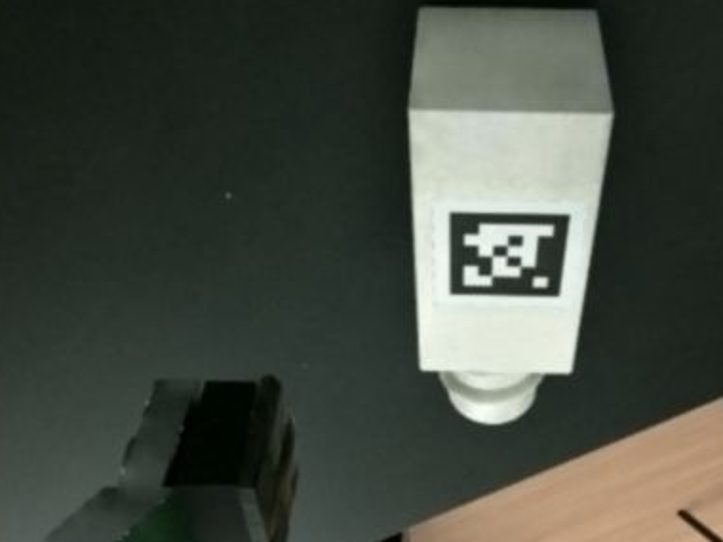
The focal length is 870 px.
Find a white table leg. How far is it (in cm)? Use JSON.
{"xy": [507, 193], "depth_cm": 13.8}
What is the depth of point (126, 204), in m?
0.181
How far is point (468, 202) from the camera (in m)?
0.139
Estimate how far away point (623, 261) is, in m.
0.191
